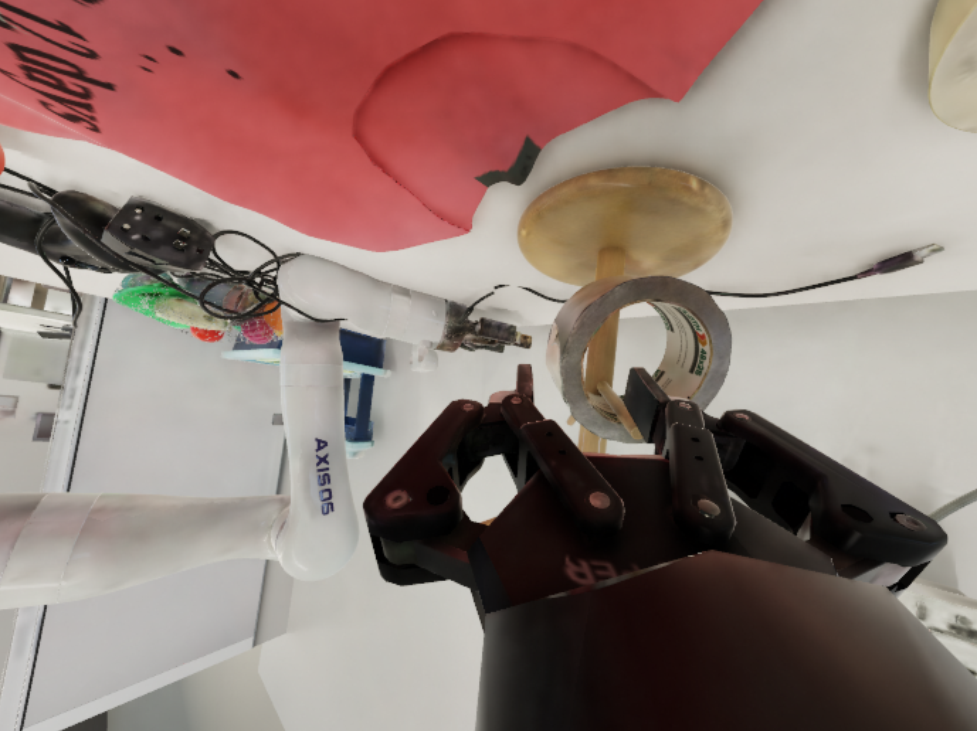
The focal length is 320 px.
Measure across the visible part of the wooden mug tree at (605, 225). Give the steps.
Actual size ≈ 15.1 cm
Opposite edges: (516, 235), (732, 213)
Apparent size = √((732 - 516)² + (235 - 213)²) = 217 px
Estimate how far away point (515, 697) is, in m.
0.04
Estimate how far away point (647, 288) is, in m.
0.18
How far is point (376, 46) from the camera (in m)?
0.13
